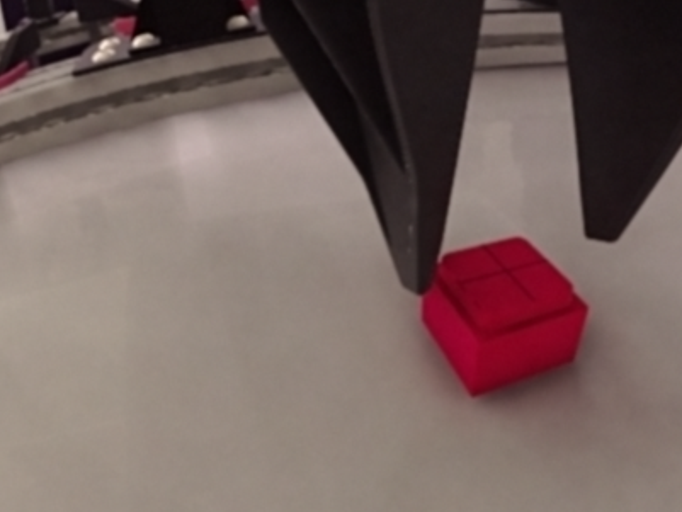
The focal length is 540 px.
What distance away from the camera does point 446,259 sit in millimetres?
134

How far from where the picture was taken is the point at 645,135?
4.32 inches

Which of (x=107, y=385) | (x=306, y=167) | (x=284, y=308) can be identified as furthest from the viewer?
(x=306, y=167)

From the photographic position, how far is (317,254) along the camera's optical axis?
0.18 metres

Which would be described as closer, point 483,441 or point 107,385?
point 483,441

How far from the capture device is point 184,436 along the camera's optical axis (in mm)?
123

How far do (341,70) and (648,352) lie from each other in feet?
0.37

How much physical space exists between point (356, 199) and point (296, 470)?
123 millimetres

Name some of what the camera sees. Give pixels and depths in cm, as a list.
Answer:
- red toy brick (511,312): 11.6 cm

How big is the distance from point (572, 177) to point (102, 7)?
34.9cm

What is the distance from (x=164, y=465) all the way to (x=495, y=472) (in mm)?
77

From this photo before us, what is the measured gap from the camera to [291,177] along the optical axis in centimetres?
23.4

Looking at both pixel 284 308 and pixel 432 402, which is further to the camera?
pixel 284 308

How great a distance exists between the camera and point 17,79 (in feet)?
1.04

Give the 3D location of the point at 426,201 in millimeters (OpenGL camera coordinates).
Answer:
(15, 10, -94)

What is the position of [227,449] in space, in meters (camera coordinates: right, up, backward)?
(-0.028, -0.045, -0.119)

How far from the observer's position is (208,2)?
0.30 meters

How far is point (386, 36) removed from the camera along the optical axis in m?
0.07
